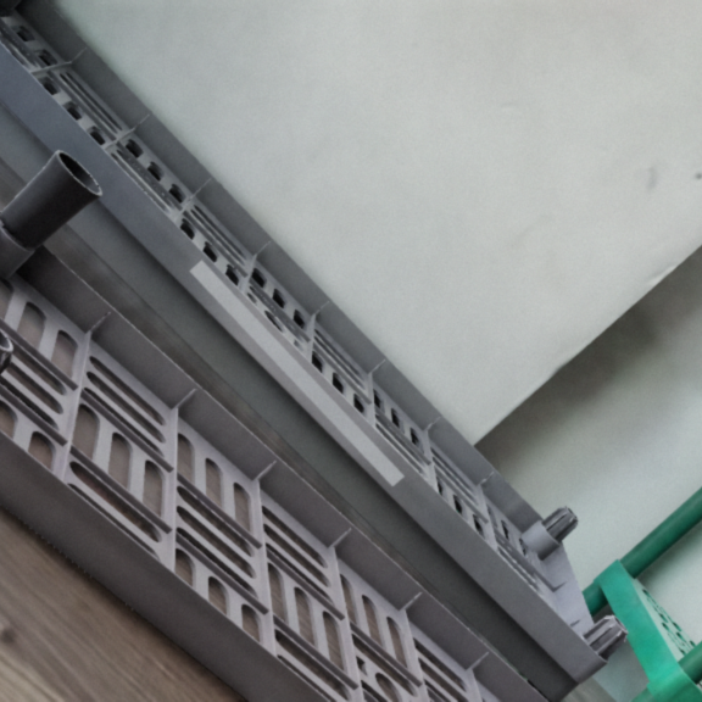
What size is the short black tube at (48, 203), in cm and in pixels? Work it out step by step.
Real size ≈ 4.6 cm
Edge pixels: (15, 237), (84, 168)
Size in pixels = sqrt((84 - 15)^2 + (237 - 168)^2) = 98 px
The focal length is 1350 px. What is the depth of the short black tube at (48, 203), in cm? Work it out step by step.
Depth = focal length * real size / size in pixels = 1350 * 4.6 / 98 = 63.4 cm
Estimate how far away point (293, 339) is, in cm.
83.2
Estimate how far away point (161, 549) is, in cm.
54.1
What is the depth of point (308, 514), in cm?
70.9
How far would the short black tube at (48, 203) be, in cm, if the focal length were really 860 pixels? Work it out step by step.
Depth = focal length * real size / size in pixels = 860 * 4.6 / 98 = 40.4 cm
